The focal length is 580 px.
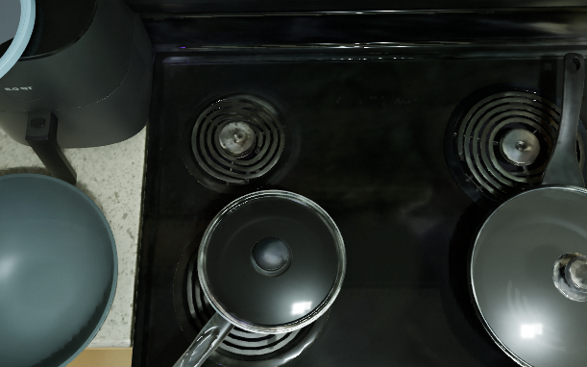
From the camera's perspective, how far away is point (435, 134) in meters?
0.918

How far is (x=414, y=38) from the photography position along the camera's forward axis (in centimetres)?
94.8

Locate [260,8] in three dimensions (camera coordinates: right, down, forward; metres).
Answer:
(-0.048, -0.258, 0.847)

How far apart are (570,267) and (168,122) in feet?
2.040

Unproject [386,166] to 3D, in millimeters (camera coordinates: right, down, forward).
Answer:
(146, -26, 902)

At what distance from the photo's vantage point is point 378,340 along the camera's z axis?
0.821 meters

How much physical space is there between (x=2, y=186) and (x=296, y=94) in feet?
1.533

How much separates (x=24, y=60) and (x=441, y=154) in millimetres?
608

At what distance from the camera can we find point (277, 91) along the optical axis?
0.945m

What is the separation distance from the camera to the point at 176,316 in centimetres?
83.5

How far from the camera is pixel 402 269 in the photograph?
33.53 inches

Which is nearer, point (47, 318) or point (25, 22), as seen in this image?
point (25, 22)

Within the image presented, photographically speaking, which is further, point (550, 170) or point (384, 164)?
point (384, 164)

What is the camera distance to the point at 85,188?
3.128ft

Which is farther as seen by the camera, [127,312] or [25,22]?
[127,312]

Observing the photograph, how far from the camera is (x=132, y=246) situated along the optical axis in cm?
92.1

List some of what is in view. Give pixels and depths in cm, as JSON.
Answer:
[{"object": "pan", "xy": [572, 95], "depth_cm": 82.8}, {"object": "air fryer", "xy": [88, 130], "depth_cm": 89.2}, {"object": "pot", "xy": [199, 354], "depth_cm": 72.2}]

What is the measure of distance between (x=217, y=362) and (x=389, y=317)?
0.253 meters
